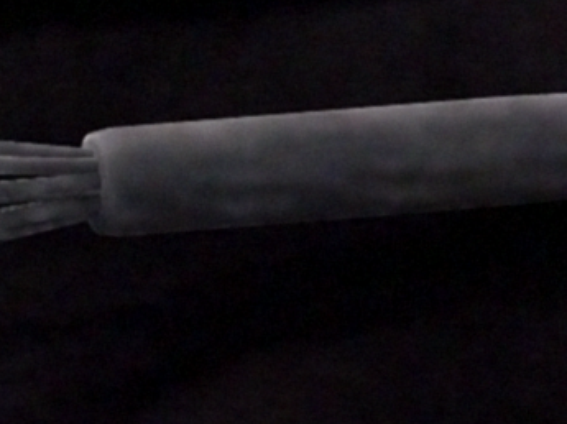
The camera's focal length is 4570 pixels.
**Depth of the point at (291, 161) from the viewer in centimetres? A rough figure will do. Tell me briefly.**
Roughly 54 cm from the viewpoint.

**What is the depth value of the point at (50, 73) in centimetres? A rough figure will do. Answer in a sentence.**
That's 59 cm.

**How far into the scene is the whisk at (166, 199), counting from the camera in centimetres? A rough figure will do. Answer in a sentence.**
The depth is 54 cm.

